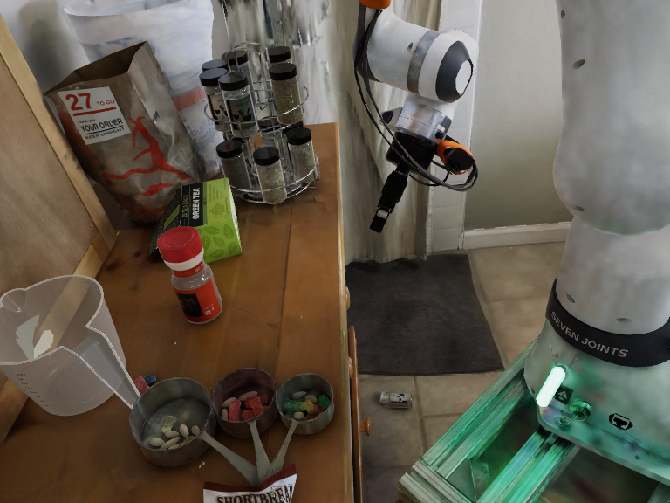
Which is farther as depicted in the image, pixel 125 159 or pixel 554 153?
pixel 554 153

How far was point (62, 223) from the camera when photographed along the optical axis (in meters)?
0.733

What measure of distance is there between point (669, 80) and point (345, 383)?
1.401 ft

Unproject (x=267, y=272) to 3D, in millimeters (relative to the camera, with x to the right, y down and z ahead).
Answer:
(-102, 31, 766)

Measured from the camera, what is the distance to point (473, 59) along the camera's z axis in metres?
0.831

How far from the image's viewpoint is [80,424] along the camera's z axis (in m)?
0.582

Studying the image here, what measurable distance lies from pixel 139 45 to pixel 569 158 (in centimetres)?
66.1

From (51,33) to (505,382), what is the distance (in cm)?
103.0

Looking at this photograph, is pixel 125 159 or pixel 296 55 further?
pixel 296 55

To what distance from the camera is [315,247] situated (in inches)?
31.59

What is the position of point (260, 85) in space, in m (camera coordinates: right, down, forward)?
(-0.226, -0.503, 1.534)

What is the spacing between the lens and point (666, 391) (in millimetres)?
506

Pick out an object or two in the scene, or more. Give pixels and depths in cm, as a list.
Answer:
- clear jug (74, 327): 64.8 cm
- spice jar (304, 155): 89.5 cm
- wire spice rack (289, 181): 92.9 cm
- brown paper bag (144, 166): 81.0 cm
- metal measuring cups (181, 398): 58.3 cm

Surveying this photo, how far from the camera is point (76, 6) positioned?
876 mm

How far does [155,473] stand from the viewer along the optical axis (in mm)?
525

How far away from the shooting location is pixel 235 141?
891 millimetres

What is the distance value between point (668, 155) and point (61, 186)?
0.743 metres

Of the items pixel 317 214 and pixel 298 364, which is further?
pixel 317 214
